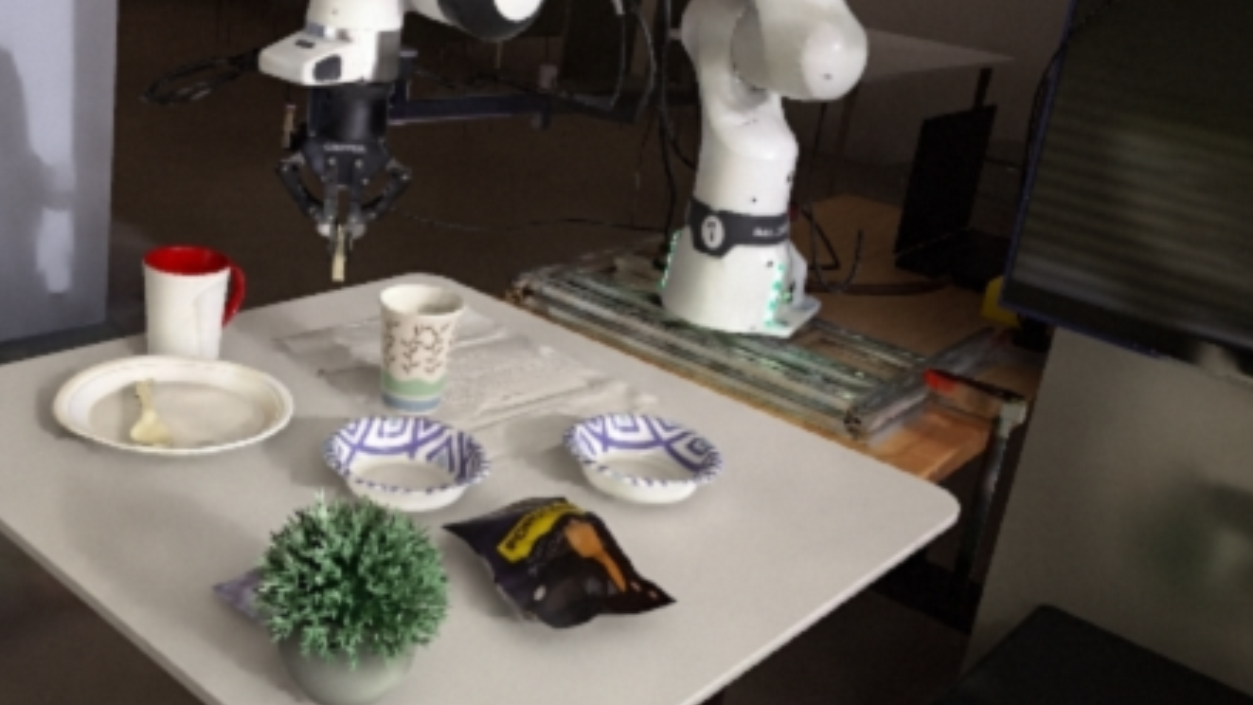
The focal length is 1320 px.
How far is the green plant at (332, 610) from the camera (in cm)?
86.7
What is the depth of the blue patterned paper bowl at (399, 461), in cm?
117.2
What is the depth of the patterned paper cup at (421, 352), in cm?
135.0
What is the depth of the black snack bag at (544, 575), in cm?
104.3
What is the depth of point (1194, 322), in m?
1.45
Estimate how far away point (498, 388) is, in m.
1.41
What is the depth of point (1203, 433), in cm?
147.0
